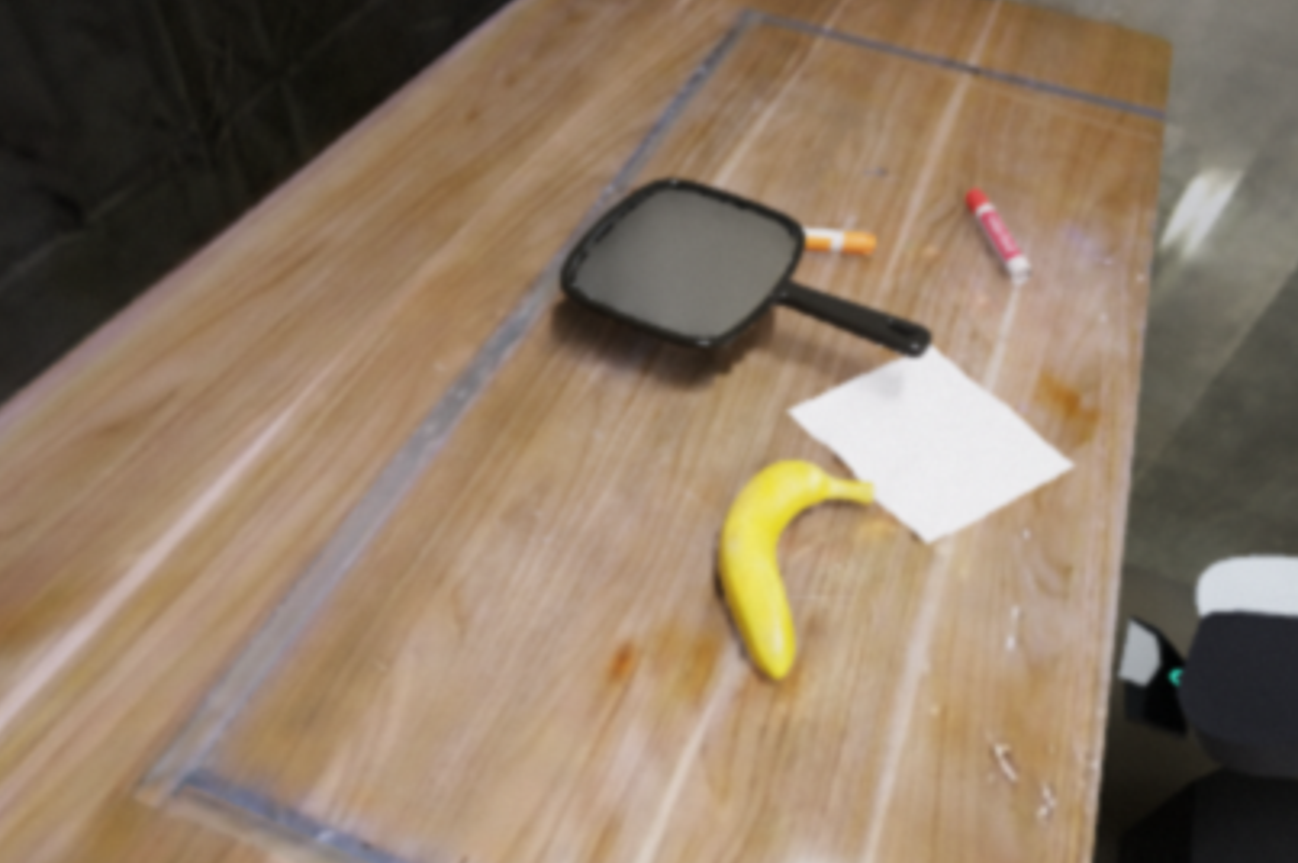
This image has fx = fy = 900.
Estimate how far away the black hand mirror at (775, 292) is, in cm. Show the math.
Real size ~ 26.9 cm
Edge pixels: (589, 230), (930, 344)
Size in pixels = sqrt((930 - 589)**2 + (344 - 230)**2) = 360 px
Distance from the camera = focal length * real size / size in pixels = 900 * 26.9 / 360 = 67.2 cm
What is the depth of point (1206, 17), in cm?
109.2
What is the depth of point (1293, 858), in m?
1.16
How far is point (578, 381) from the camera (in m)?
0.67
